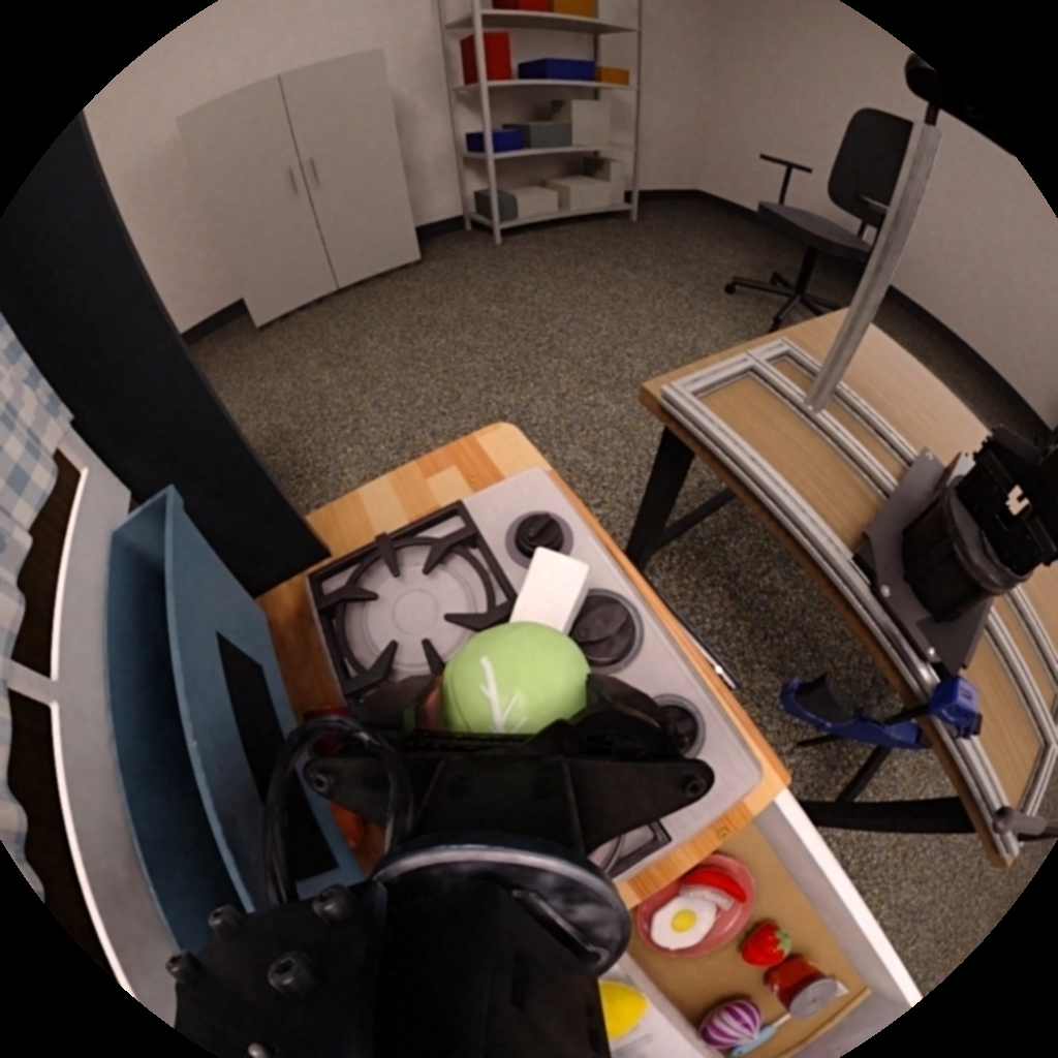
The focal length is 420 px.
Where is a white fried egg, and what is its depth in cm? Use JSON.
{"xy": [674, 919], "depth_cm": 21.2}
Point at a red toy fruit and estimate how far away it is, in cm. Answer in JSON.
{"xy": [766, 939], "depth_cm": 17.6}
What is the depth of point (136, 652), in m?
0.13
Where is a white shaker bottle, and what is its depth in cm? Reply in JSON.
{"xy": [557, 579], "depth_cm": 24.0}
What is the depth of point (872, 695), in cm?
67.5
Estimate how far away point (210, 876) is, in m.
0.09
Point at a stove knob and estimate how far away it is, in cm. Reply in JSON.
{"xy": [531, 533], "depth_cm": 28.4}
